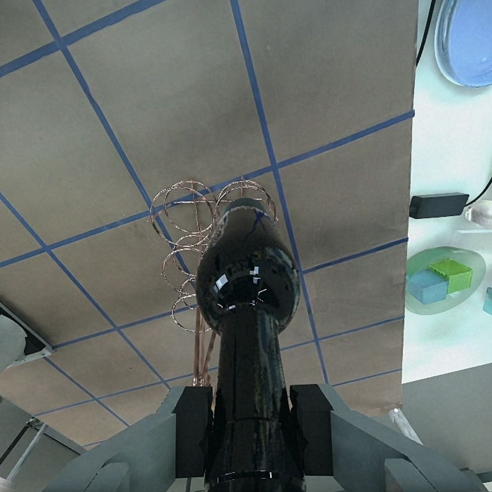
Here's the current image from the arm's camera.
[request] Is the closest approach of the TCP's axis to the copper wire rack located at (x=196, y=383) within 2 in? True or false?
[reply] true
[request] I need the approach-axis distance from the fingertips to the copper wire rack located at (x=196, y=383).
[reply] 4.8 cm.
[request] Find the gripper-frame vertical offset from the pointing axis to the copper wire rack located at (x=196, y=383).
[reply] 1.8 cm down.
